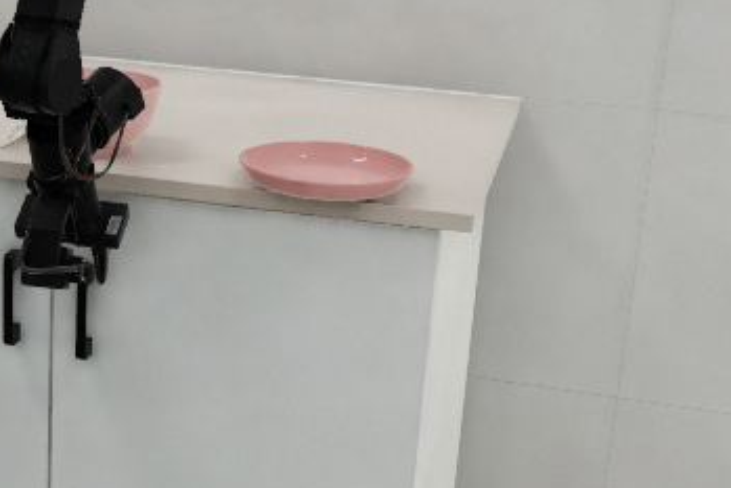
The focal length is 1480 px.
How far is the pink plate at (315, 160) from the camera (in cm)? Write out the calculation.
Actual size: about 17.1 cm
Edge pixels: (243, 170), (414, 170)
Apparent size = 414 - 243 = 171 px
Depth = focal length * actual size / apparent size = 1480 * 17.1 / 171 = 148.0 cm
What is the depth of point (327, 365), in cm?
148.1
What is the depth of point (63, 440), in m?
1.595
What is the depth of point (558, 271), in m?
1.972
